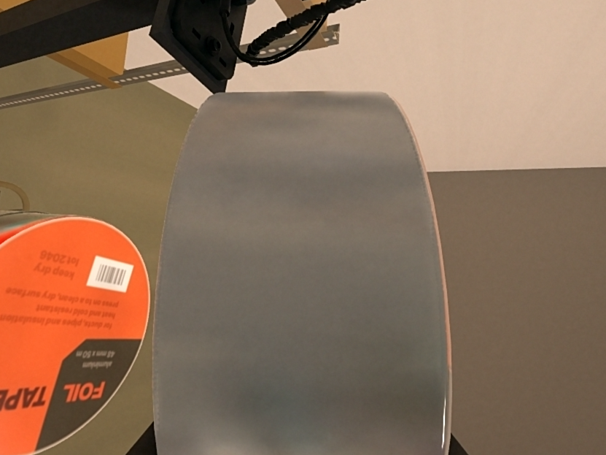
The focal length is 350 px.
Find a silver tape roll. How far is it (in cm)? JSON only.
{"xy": [337, 421], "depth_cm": 6.0}
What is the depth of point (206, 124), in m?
0.082
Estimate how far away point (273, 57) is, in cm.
26.4
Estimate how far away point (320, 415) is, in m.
0.060
